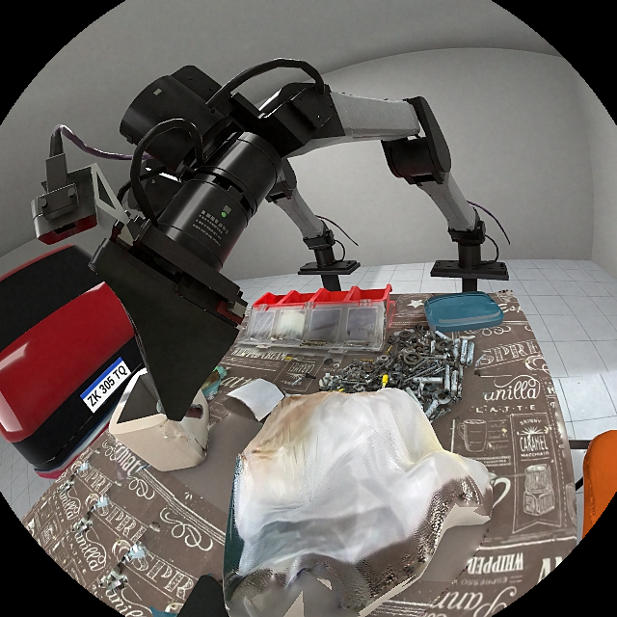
> farther from camera: the white curved sheet at pixel (260, 388) or the red organizer box at pixel (327, 317)?
red organizer box
> Camera distance of the plastic bag at pixel (340, 489) in meters?
0.145
> How far back from the lens is pixel (306, 436) in meters?
0.193
> What depth would a depth sensor at the camera report for pixel (367, 111) in meters?
0.206
> How far back from the lens is pixel (496, 323) in meters?
0.342
